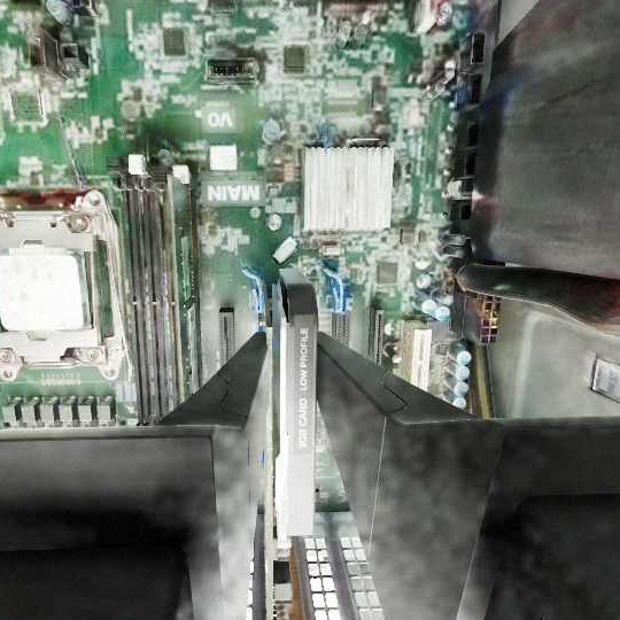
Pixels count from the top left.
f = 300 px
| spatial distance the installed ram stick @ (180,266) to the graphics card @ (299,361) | 70 millimetres. |
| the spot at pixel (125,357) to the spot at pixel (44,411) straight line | 52 millimetres. |
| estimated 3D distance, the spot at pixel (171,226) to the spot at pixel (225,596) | 108 millimetres. |
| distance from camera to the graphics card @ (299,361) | 94 millimetres. |
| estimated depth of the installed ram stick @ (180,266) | 122 millimetres. |
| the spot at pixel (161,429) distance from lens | 30 millimetres. |
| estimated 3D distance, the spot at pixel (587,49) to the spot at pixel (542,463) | 120 millimetres. |
